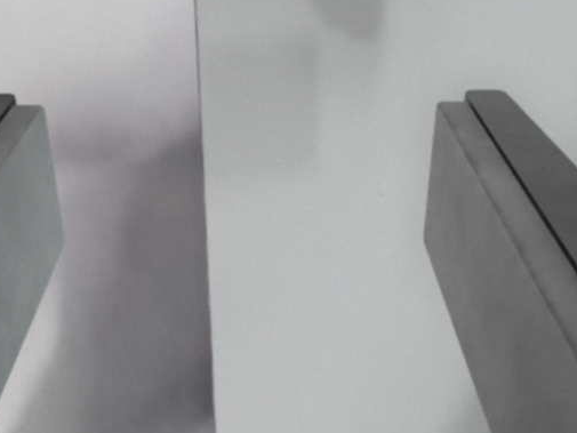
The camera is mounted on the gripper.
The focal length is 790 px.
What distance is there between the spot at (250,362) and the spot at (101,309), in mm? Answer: I'd say 27 mm.
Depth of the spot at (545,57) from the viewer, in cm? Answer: Around 11.3 cm.
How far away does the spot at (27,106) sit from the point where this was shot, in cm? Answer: Maybe 8.2 cm.
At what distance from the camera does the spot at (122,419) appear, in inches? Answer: About 5.8 in from the camera.
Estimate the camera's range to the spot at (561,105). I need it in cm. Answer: About 11.7 cm.
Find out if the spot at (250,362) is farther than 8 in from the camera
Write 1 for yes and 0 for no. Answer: 0
